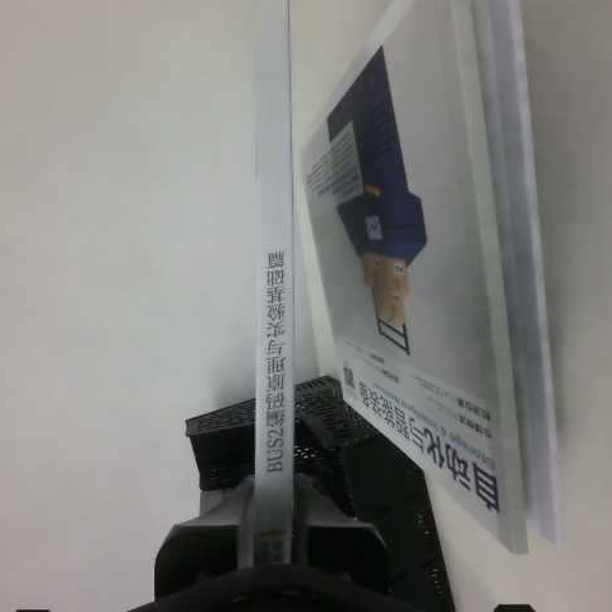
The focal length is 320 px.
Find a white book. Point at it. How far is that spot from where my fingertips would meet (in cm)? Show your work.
Where the fingertips would meet: at (276, 496), depth ≈ 16.2 cm
White book: at (389, 120), depth ≈ 18.1 cm
Ahead = object depth − fingertip depth = 18.1 − 16.2 = 1.9 cm
Right of the fingertips ≈ 6.4 cm
Down from the fingertips ≈ -20.1 cm
Distance = √(ahead² + right² + down²) = √(1.9² + 6.4² + (-20.1)²) = 21.2 cm
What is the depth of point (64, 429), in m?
0.544
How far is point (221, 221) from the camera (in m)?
0.514
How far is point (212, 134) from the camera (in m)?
0.472
